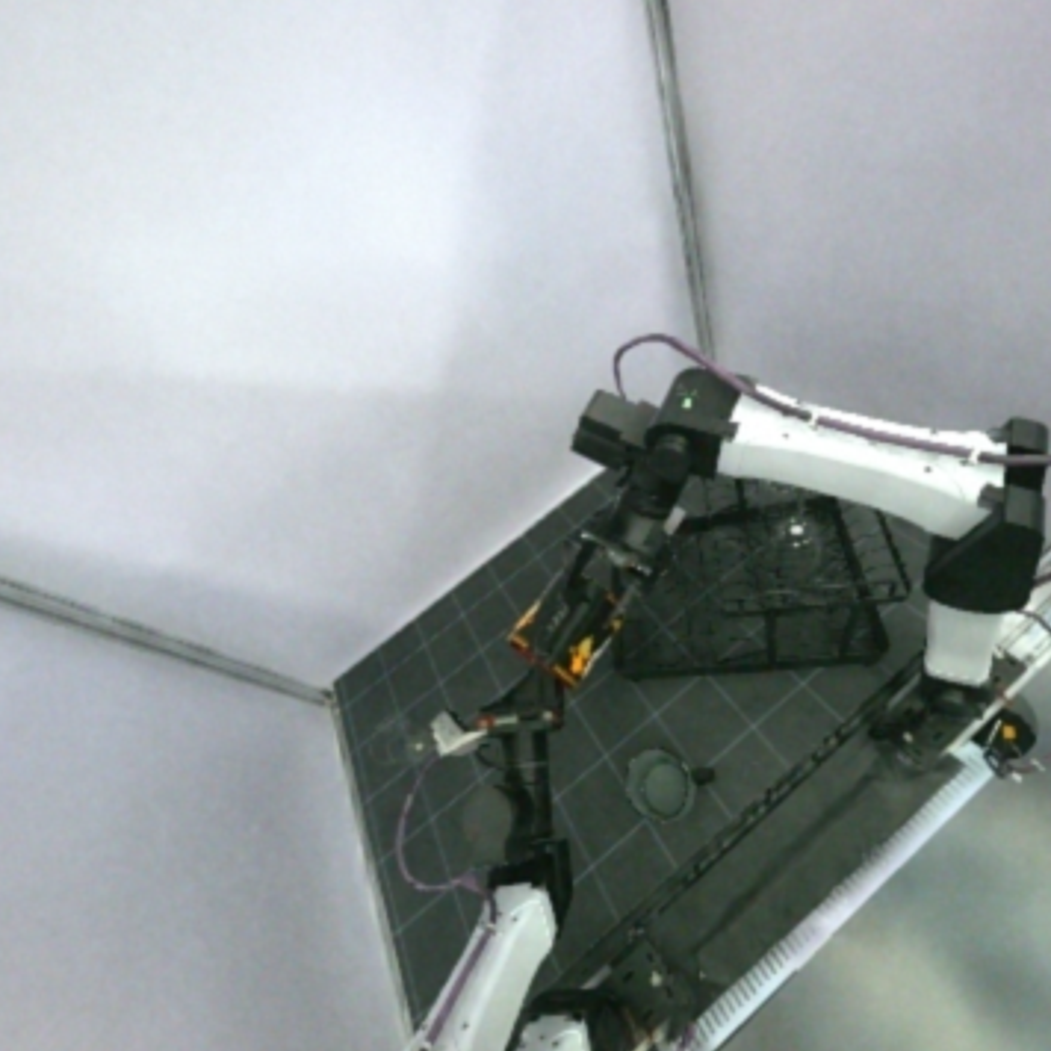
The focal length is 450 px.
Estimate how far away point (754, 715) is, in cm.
70.7
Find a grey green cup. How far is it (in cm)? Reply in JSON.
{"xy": [650, 786], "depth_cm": 69.3}
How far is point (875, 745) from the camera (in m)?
0.63
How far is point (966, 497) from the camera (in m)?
0.30
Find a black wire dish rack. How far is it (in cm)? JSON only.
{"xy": [698, 524], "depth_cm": 85.6}
